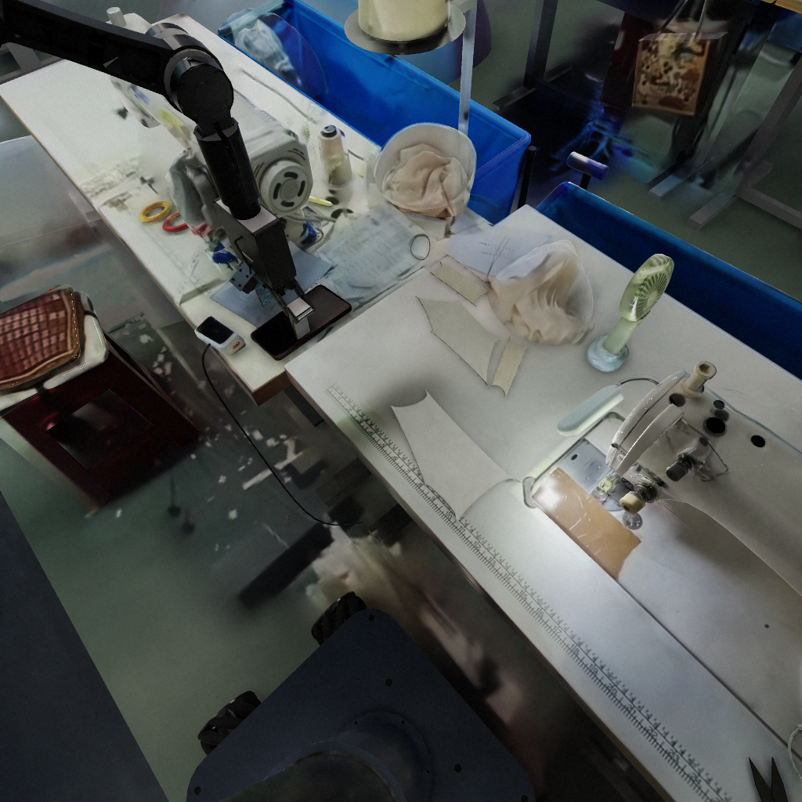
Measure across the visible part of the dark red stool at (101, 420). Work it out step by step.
Physical span ≈ 38.5 cm
Opposite edges: (40, 472), (153, 378)
Span in the image = √((153 - 40)² + (472 - 378)²) = 147 px
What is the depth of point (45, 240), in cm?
136.9
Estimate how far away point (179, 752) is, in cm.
118.2
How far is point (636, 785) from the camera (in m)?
1.11
